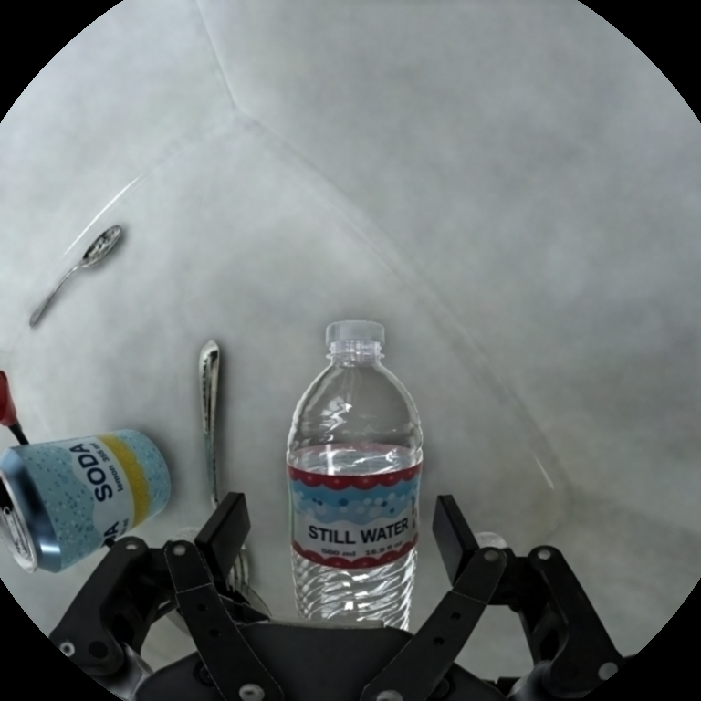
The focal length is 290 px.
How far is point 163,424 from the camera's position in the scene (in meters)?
0.17

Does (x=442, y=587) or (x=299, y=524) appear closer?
(x=299, y=524)

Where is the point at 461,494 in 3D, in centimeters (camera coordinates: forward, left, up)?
(15.5, -6.9, -8.9)

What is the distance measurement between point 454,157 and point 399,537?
145 mm

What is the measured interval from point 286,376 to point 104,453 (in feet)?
0.40

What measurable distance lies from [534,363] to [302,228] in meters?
0.16

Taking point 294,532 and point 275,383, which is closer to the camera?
point 294,532

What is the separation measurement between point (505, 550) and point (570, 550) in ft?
0.39

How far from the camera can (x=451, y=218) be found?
0.11m

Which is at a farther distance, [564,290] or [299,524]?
[299,524]

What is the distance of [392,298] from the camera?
0.558ft

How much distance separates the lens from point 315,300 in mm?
173

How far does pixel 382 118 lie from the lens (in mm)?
89

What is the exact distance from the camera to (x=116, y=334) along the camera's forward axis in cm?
17.6

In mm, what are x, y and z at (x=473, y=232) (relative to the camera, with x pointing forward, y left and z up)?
(100, -49, 47)

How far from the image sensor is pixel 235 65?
5.02 inches

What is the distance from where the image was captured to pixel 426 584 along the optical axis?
0.481 ft
